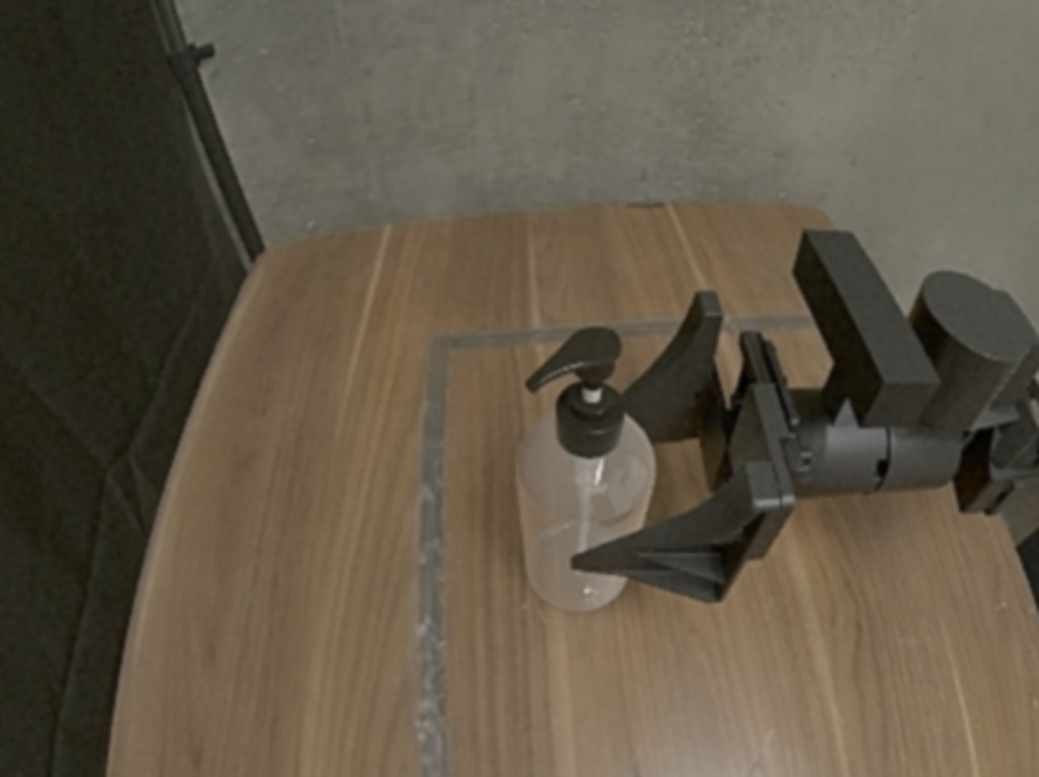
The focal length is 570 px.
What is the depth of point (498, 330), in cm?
52.7
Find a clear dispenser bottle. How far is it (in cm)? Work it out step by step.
Position in the image: (557, 488)
Opposite edges: (520, 510), (647, 510)
Size in pixels = 647 - 520 = 127 px
Real size ≈ 6.3 cm
Depth = focal length · real size / size in pixels = 570 · 6.3 / 127 = 28.3 cm
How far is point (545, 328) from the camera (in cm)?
52.5
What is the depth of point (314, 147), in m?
0.572
